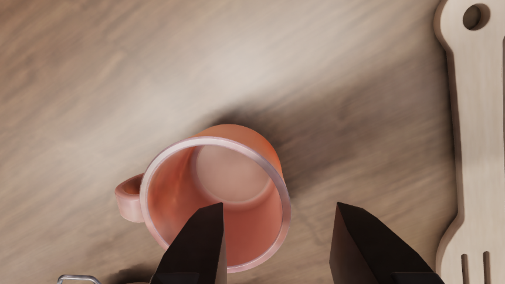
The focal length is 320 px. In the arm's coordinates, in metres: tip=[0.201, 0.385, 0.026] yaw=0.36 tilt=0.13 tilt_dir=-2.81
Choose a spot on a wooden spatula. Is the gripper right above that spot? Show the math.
Wooden spatula: at (485, 259)
Where the gripper would land: (282, 216)
Offset right in the image ≈ 0.099 m
Offset up in the image ≈ -0.039 m
Image right, in the arm's axes = (cos(yaw), sin(yaw)) = (cos(0.36), sin(0.36)) = (0.936, 0.352)
Image up, in the arm's axes = (-sin(yaw), cos(yaw)) = (-0.352, 0.936)
Move = offset right * image right + offset up * image up = 0.099 * (0.936, 0.352) + (-0.039) * (-0.352, 0.936) = (0.106, -0.002) m
New position = tip + move = (0.201, 0.385) + (0.106, -0.002) = (0.307, 0.383) m
Distance to move = sqrt(0.106^2 + (-0.002)^2) = 0.106 m
Lined up (within 0.02 m)? 0.106 >= 0.02, so no
